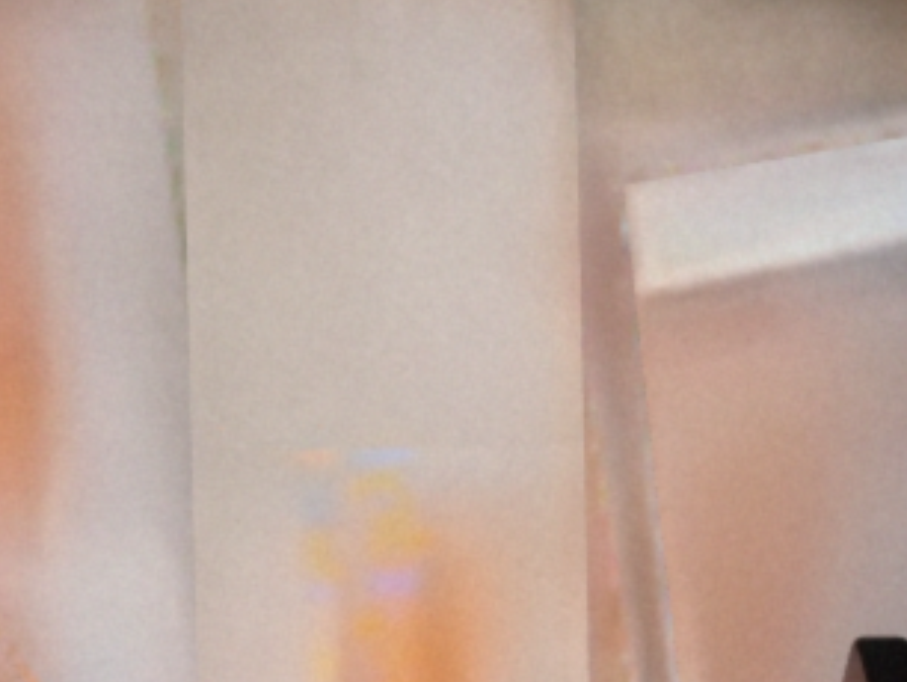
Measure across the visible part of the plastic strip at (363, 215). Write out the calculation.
True size ≈ 4.5 cm
Edges: (186, 220), (577, 211)
Size in pixels = √((577 − 186)² + (220 − 211)²) = 391 px
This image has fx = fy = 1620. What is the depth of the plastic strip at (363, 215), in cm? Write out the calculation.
Depth = focal length × true size / size in pixels = 1620 × 4.5 / 391 = 18.6 cm
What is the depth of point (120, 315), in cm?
19.4
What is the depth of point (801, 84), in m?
0.194
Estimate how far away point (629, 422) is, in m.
0.196
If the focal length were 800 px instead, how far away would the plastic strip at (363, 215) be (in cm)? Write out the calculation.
Depth = focal length × true size / size in pixels = 800 × 4.5 / 391 = 9.2 cm
